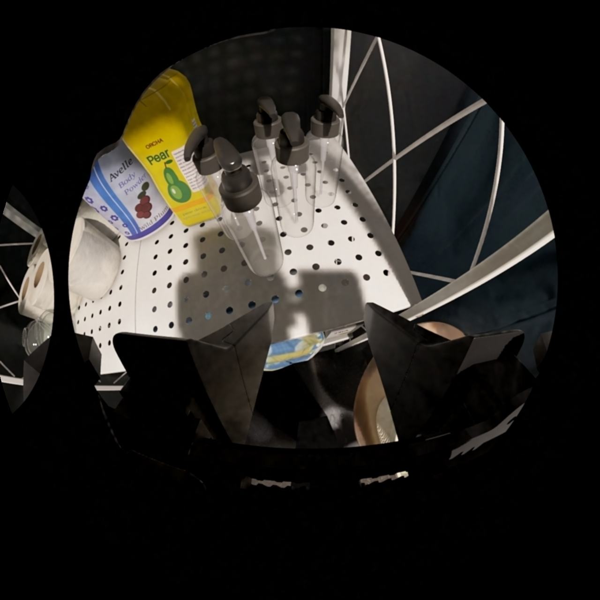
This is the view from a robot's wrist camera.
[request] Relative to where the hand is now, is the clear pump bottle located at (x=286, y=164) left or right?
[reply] left
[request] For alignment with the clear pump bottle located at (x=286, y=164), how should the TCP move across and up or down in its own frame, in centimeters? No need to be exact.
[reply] left: 2cm, up: 9cm
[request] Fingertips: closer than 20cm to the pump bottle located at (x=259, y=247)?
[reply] yes
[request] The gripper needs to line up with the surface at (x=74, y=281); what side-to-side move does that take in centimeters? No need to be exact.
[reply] left: 31cm
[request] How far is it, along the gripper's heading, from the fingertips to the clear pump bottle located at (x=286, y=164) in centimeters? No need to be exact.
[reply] 7cm
